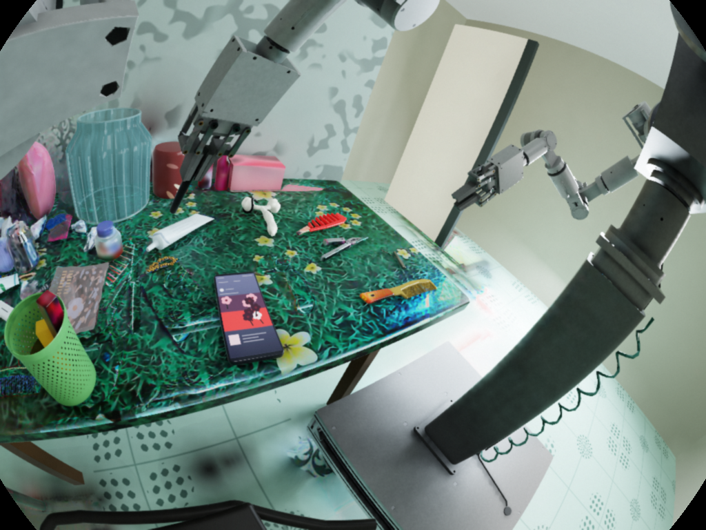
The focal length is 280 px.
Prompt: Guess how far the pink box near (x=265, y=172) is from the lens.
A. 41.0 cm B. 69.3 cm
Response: B

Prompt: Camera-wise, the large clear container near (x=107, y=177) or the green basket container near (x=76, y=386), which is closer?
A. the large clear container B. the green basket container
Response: B

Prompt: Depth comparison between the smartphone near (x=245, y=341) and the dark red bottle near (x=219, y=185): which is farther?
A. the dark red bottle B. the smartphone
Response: A

